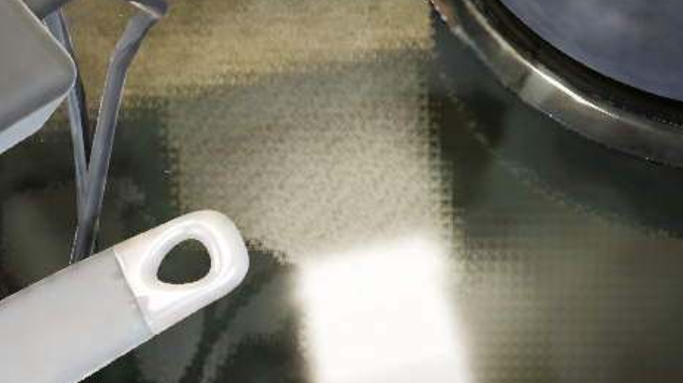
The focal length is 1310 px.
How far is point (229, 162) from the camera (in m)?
0.404
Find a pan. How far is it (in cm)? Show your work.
Location: (5, 377)
Edge pixels: (51, 275), (106, 365)
Span in the image = √((106 - 51)² + (365 - 275)²) = 105 px
Physical span ≈ 2.3 cm
Depth = focal length × physical span / span in the image = 1310 × 2.3 / 105 = 28.7 cm
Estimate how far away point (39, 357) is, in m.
0.282
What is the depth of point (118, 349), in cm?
28.4
